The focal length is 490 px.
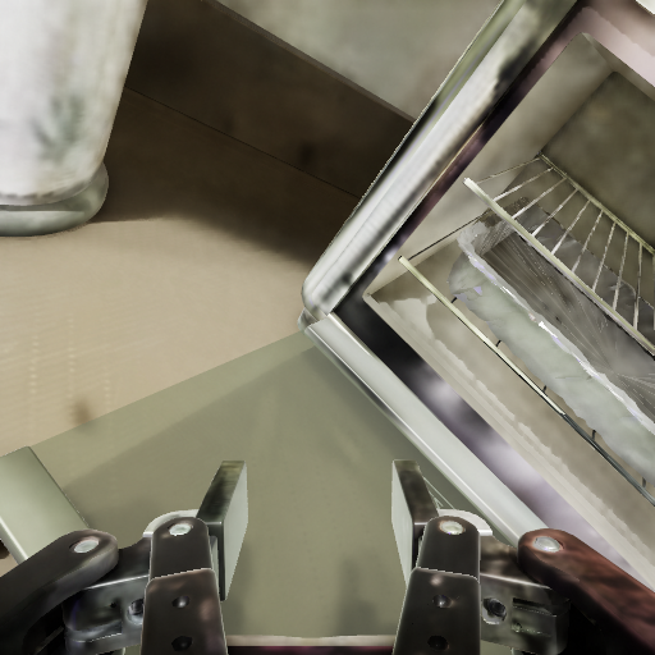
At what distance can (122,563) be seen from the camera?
0.105 meters

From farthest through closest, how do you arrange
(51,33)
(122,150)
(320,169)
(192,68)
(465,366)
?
(320,169), (192,68), (122,150), (465,366), (51,33)

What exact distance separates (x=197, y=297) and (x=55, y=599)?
10.27 inches

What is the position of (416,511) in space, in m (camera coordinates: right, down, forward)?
(0.022, 0.045, 0.120)

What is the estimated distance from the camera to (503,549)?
0.109 m

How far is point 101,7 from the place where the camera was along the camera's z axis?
23.1 cm

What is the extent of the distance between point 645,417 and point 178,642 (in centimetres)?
28.2

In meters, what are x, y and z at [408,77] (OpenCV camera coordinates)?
(0.083, -0.256, 0.505)

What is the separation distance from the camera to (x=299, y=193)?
0.512 meters

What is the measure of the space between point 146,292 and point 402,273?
197mm

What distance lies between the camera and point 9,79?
23.1 centimetres

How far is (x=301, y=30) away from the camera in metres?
0.464

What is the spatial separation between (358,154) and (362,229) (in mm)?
265

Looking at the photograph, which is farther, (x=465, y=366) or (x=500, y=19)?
(x=465, y=366)

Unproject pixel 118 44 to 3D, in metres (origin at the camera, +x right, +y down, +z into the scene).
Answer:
(-0.109, -0.148, 0.258)

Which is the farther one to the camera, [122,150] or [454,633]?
[122,150]

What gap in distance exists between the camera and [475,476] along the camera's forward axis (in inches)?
11.96

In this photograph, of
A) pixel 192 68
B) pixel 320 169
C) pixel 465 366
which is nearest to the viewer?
pixel 465 366

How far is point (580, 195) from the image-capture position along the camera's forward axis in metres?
0.477

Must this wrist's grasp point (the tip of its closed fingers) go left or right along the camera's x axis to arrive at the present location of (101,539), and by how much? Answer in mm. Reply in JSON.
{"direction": "left", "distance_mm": 45}

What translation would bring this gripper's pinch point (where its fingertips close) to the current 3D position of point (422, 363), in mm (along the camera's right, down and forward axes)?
(66, -26, 171)

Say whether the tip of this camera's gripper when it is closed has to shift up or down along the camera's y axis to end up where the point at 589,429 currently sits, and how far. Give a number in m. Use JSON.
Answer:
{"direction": "down", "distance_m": 0.033}

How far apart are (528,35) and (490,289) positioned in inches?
5.30

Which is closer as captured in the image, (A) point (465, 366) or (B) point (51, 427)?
(B) point (51, 427)

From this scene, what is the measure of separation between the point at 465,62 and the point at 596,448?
0.230 metres

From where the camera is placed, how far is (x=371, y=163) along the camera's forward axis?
550mm

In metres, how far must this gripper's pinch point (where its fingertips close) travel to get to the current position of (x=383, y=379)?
0.177
